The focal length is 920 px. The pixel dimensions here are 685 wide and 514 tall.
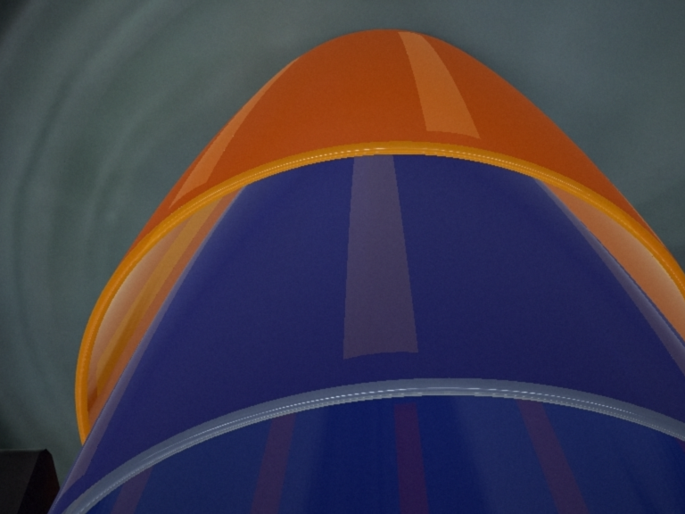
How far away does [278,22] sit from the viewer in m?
0.168

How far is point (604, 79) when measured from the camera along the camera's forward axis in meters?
0.173

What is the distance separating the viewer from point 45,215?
0.624 feet

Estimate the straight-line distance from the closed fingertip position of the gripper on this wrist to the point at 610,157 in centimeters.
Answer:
9.5

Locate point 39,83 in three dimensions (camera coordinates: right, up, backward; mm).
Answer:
(-57, 33, -175)

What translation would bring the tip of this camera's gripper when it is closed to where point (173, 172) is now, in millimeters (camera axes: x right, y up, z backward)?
(-41, 40, -74)

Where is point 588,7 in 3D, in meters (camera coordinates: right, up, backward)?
(0.044, 0.045, -0.166)

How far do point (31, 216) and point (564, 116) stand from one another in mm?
109

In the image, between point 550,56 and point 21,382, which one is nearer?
point 550,56

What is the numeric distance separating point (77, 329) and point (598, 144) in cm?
11.8

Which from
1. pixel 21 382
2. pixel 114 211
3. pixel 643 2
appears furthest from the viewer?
pixel 21 382

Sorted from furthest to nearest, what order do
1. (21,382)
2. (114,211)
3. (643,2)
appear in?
(21,382) → (114,211) → (643,2)

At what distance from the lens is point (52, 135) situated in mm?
180

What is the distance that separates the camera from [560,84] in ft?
0.570

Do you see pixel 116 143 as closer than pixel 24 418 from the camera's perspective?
Yes

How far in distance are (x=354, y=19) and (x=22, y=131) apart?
68 mm

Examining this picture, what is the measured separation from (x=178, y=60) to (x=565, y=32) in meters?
0.071

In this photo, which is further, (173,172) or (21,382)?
(21,382)

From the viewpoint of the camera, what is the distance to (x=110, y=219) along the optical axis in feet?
0.626

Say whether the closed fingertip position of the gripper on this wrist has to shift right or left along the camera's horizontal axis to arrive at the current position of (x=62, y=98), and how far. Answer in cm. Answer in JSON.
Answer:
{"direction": "left", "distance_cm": 6.0}

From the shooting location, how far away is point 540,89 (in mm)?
174

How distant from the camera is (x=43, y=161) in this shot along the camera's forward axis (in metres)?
0.183

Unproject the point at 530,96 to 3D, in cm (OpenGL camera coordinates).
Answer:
(3.6, 3.0, -17.5)

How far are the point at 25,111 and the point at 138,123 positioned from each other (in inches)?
0.84

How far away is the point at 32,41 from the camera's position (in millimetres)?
170

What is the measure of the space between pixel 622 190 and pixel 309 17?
0.071m
